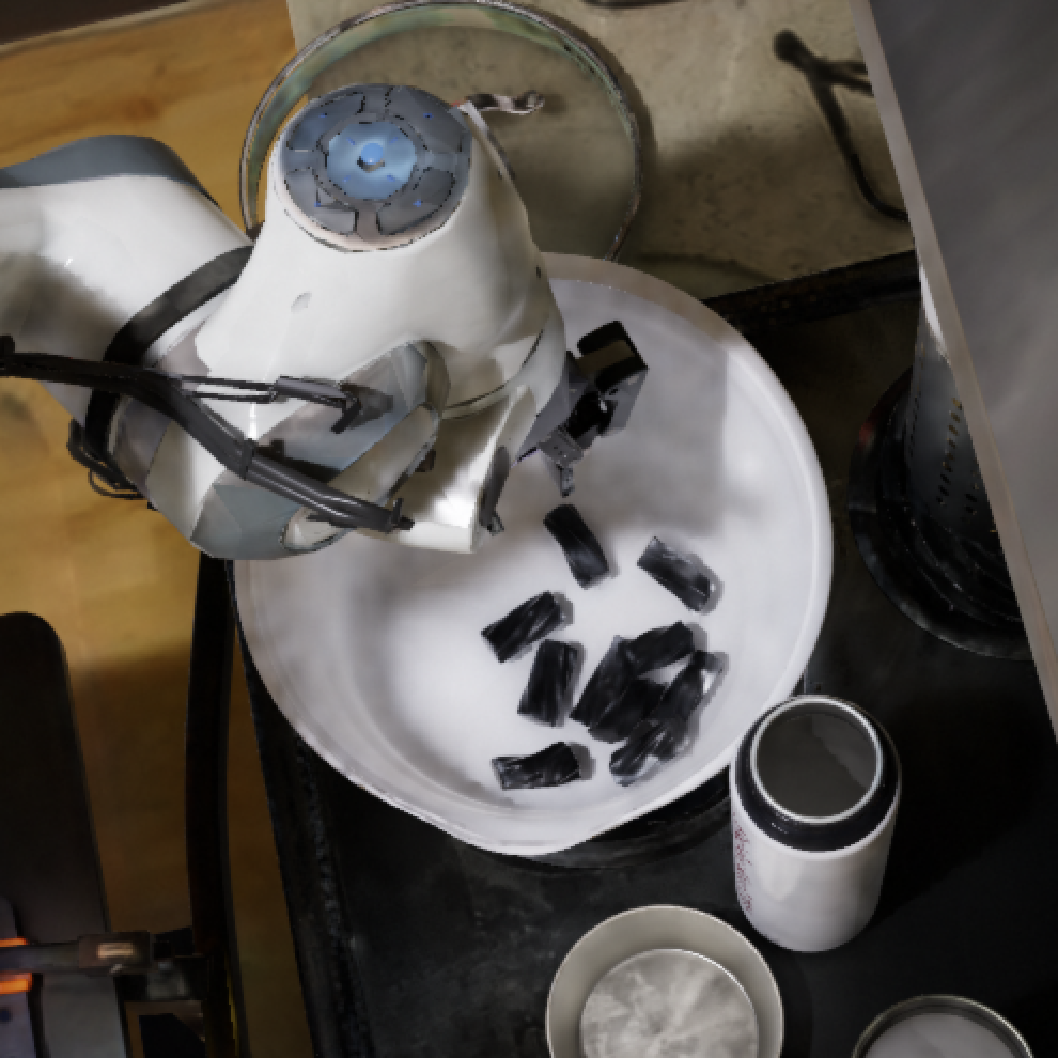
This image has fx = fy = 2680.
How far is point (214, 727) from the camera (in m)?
1.440
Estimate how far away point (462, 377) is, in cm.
101.4
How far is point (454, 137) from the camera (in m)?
0.931
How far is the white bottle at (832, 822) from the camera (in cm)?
114.1
